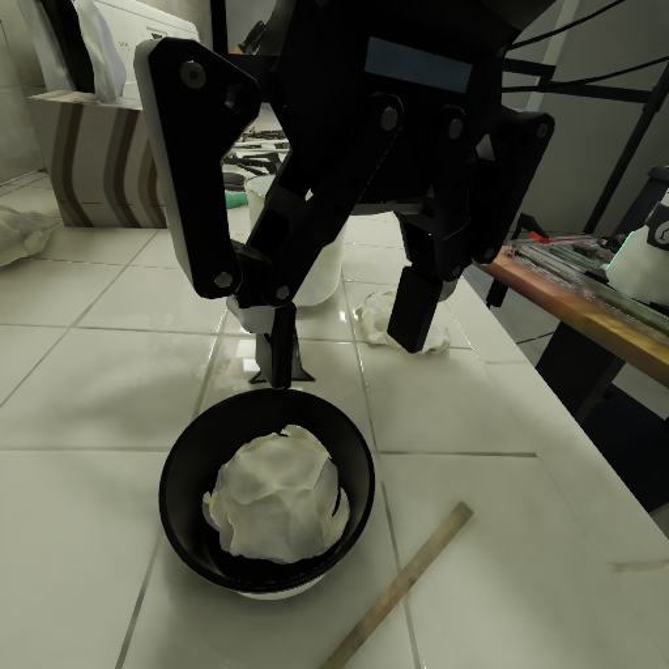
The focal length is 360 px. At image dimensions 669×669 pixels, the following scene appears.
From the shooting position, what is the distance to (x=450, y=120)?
10.8 cm

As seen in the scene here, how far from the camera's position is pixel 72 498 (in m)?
0.18

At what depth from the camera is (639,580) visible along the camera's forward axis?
0.583 feet

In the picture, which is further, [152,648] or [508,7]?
[152,648]

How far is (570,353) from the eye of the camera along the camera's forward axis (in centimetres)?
69.5

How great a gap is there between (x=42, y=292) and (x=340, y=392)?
0.899 ft

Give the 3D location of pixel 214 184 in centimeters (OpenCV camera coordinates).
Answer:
(-2.9, -3.6, 8.9)

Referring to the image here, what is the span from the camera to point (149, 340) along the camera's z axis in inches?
11.00

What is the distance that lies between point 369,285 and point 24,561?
1.093ft

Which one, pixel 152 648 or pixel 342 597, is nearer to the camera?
pixel 152 648

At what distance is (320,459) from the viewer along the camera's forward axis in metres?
0.17

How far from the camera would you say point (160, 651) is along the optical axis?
0.14 m

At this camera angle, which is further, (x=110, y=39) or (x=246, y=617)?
(x=110, y=39)

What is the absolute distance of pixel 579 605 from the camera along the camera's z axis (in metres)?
0.17

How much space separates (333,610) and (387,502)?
0.06 metres

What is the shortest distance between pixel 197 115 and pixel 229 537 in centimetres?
14.7

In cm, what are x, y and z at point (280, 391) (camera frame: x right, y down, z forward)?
(-2.9, 3.0, 19.3)
